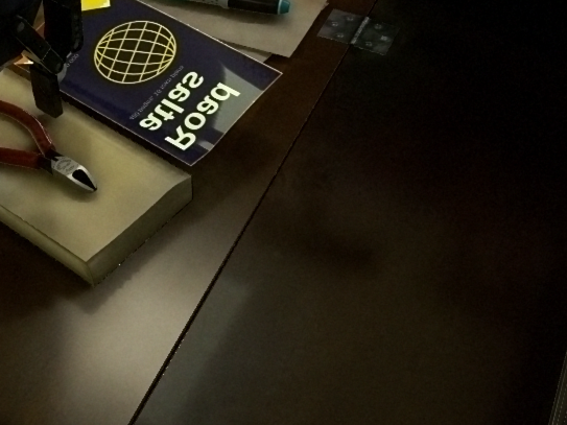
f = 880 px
- Estimate the camera's range to the red pliers near column 65, row 167. Use inches. Return JSON.
- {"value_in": 23.0}
- The red pliers near column 65, row 167 from point column 213, row 25, distance, in inches? Return JSON.
- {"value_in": 9.0}
- Need depth of point column 305, row 377 from the camera. Use inches. Return JSON.
- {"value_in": 21.2}
- For point column 213, row 25 and point column 431, row 382, how much farther from the camera is the first, in inches? Return JSON.
- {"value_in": 8.1}
- Distance between point column 32, row 36 and point column 50, row 406 please
Use inches. Return JSON.
- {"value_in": 9.2}
- 50in — is point column 448, row 172 closer than that to the camera? Return JSON.
- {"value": true}
